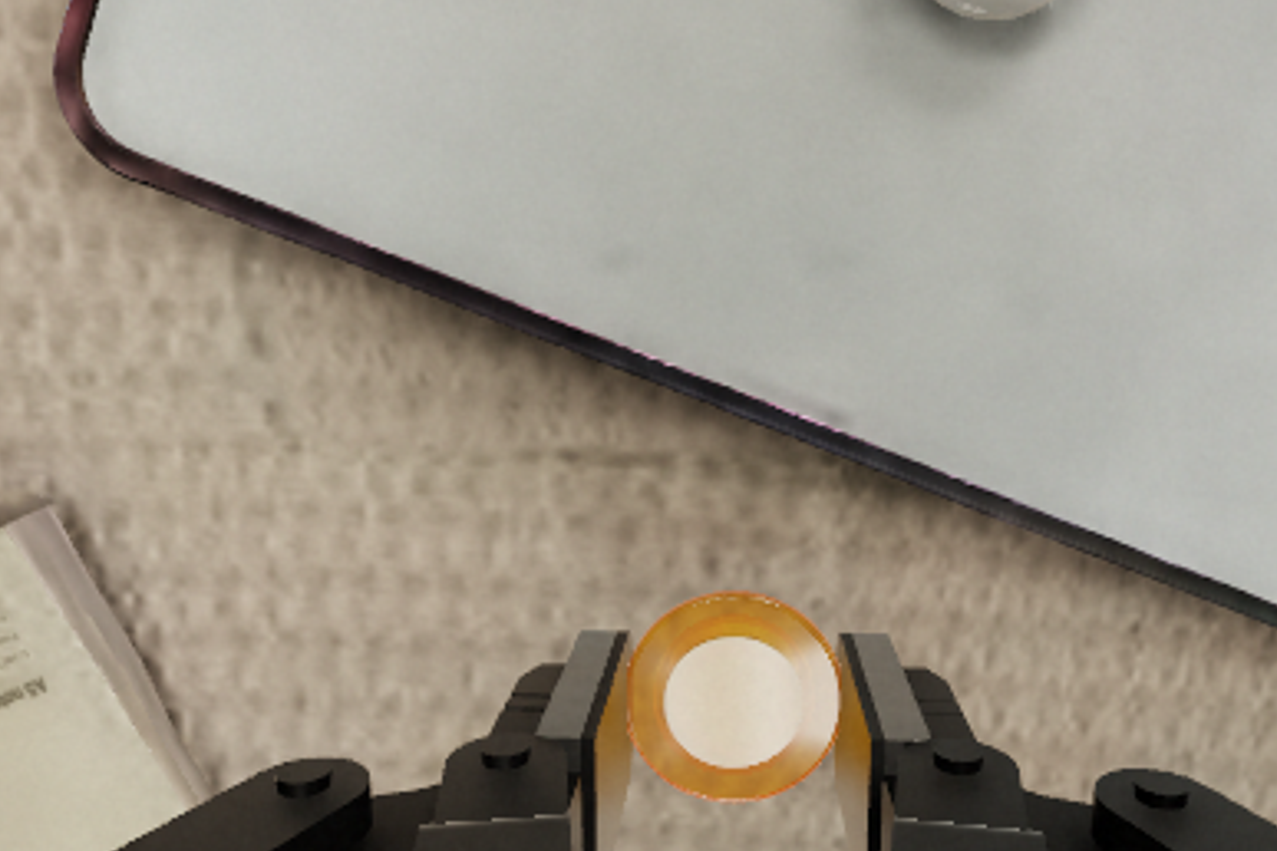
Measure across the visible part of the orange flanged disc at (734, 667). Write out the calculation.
Physical span ~ 3.0 cm
Endpoints: (734, 590), (734, 800)
Apparent span = 800 - 590 = 210 px
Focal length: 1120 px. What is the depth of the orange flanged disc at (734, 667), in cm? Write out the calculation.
Distance from the camera = focal length * physical span / apparent span = 1120 * 3.0 / 210 = 16.0 cm
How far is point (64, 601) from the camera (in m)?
0.18
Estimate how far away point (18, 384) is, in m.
0.19
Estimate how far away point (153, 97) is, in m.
0.17
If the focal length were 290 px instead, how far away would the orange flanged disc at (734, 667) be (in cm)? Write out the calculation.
Distance from the camera = focal length * physical span / apparent span = 290 * 3.0 / 210 = 4.1 cm
